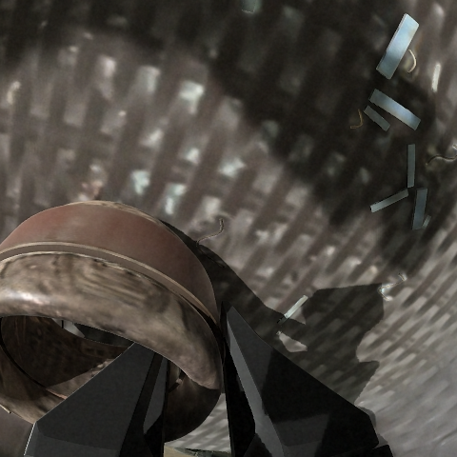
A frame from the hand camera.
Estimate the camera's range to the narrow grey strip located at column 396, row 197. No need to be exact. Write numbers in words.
Eleven centimetres.
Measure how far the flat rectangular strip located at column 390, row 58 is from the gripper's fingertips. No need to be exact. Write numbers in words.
Thirteen centimetres.
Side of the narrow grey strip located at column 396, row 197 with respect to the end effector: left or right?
Right.
